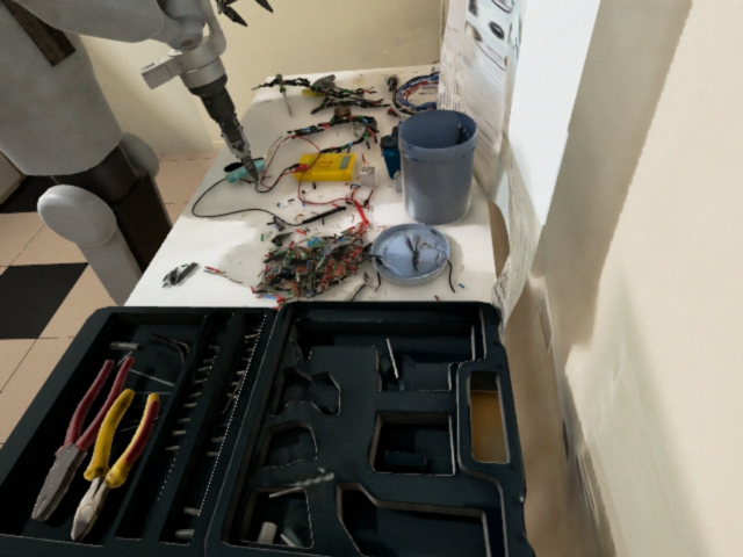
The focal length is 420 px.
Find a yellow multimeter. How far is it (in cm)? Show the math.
Location: (326, 164)
Edge pixels: (291, 167), (354, 167)
Apparent size = 354 - 291 = 63 px
Actual size ≈ 13.7 cm
Distance from the camera = focal length * actual size / apparent size = 420 * 13.7 / 63 = 91.3 cm
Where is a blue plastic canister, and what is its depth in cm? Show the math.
Location: (423, 138)
Edge pixels: (437, 109), (437, 224)
Apparent size = 224 - 109 = 115 px
Actual size ≈ 20.6 cm
Distance from the camera = focal length * actual size / apparent size = 420 * 20.6 / 115 = 75.2 cm
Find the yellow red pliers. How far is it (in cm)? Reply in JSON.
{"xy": [105, 435], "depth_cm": 53.2}
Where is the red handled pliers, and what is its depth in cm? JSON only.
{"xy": [76, 443], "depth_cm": 53.7}
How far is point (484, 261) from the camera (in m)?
0.71
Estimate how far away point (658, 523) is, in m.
0.34
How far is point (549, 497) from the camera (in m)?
0.71
